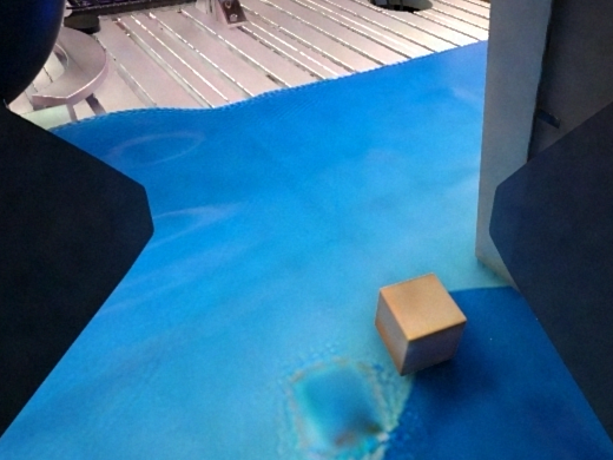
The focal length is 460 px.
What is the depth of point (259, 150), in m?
0.356
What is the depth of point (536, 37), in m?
0.152
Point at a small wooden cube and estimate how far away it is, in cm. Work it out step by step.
Pixel: (412, 327)
Opposite edges: (400, 282), (440, 361)
Apparent size = sqrt((440 - 400)^2 + (361 - 282)^2) = 89 px
Real size: about 4.2 cm
Distance = focal length * real size / apparent size = 460 * 4.2 / 89 = 21.7 cm
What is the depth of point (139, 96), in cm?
44.2
